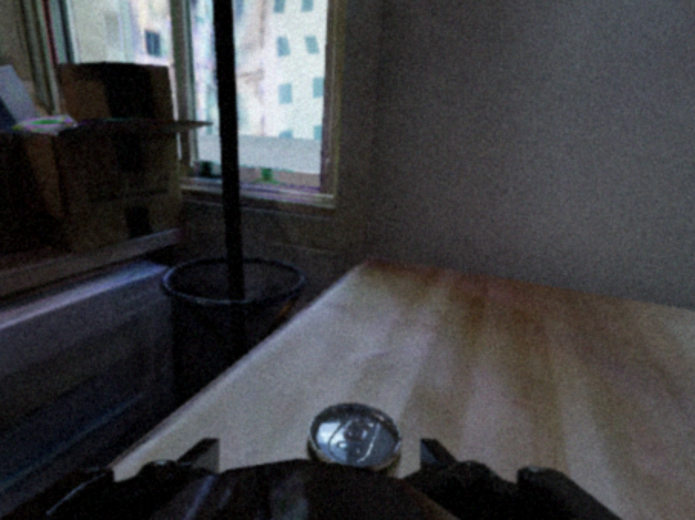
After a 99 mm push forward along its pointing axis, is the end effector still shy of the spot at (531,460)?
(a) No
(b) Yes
(b) Yes
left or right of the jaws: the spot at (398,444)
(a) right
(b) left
(a) right
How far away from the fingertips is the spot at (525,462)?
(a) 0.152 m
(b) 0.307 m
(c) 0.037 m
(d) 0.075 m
(b) 0.307 m
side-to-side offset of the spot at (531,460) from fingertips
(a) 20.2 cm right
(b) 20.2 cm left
(a) 20.2 cm right
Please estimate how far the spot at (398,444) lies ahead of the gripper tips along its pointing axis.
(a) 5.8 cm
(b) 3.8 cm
(b) 3.8 cm
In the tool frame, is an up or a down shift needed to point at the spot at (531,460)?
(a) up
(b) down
(b) down
